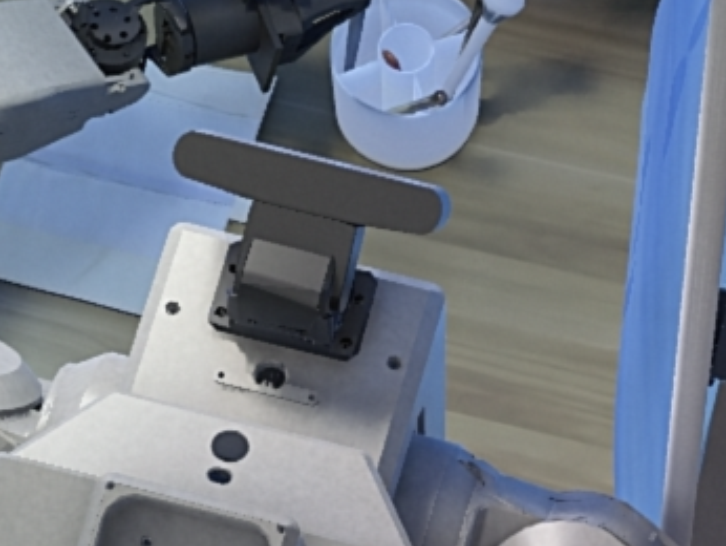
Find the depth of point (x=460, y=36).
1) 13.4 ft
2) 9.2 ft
1

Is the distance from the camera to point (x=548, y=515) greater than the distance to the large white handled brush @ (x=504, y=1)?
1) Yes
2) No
2

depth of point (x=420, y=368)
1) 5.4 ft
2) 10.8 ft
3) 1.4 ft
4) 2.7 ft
2

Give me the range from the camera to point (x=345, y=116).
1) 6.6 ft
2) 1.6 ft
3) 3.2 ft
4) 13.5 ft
4

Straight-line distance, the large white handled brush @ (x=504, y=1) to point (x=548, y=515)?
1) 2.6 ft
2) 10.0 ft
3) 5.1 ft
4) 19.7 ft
1

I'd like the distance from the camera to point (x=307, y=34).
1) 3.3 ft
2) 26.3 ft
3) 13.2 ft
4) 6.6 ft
3

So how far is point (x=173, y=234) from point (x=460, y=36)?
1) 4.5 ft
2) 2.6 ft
2

